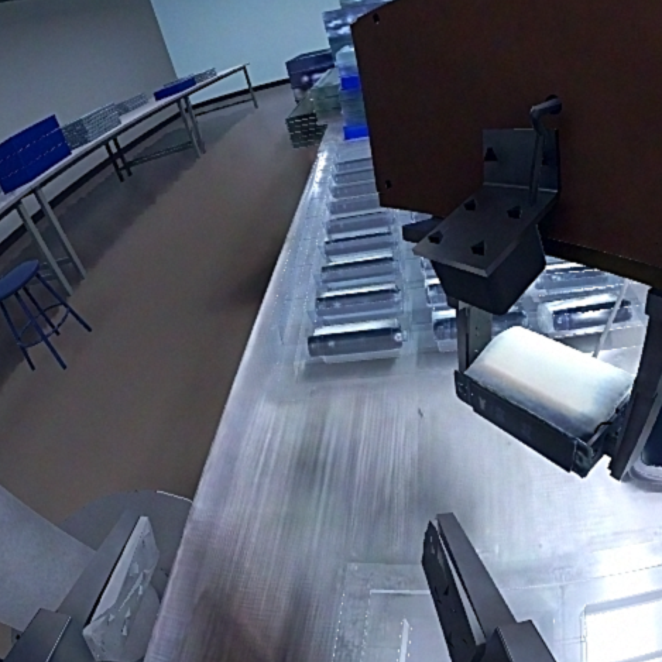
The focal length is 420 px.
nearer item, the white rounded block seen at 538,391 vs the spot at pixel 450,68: the spot at pixel 450,68
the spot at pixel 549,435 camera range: 13.4 cm
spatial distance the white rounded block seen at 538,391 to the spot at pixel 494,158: 9.0 cm
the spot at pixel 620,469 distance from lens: 11.7 cm
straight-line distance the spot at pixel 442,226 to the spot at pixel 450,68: 5.4 cm
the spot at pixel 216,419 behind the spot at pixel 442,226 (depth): 120.5 cm
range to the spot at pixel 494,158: 11.0 cm
